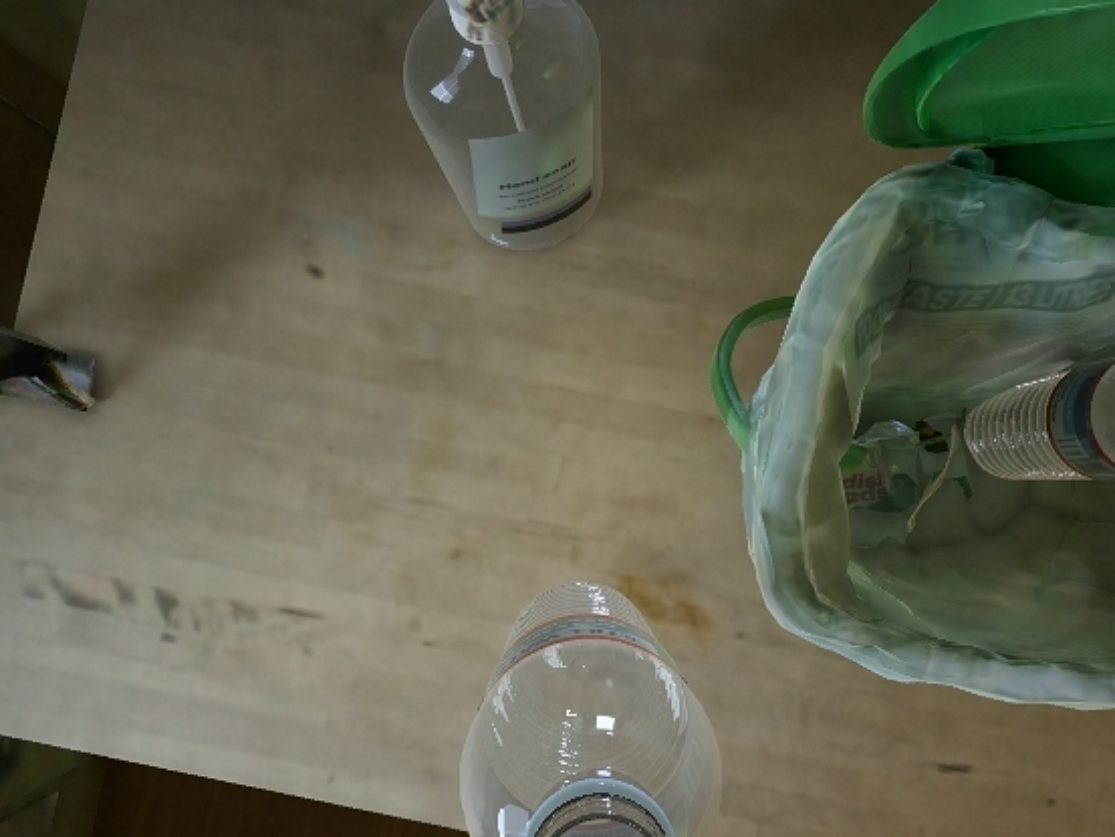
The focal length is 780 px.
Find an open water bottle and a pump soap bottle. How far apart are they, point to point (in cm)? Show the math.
Open water bottle: at (1057, 418), depth ≈ 39.6 cm
Pump soap bottle: at (547, 140), depth ≈ 36.1 cm
Difference in the image plane ≈ 28.8 cm
Depth difference = 39.6 − 36.1 = 3.5 cm
Straight-line distance = √(difference in the image plane² + depth difference²) = √(28.8² + 3.5²) = 29.0 cm
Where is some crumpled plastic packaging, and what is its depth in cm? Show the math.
Location: (868, 472)
Edge pixels: (897, 421), (913, 530)
Span in the image = √((913 − 897)² + (530 − 421)²) = 110 px
Actual span ≈ 7.1 cm
Depth = focal length × actual span ÷ span in the image = 780 × 7.1 ÷ 110 = 50.3 cm
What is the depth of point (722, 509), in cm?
51.5
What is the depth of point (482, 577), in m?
0.515
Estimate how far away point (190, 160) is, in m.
0.524
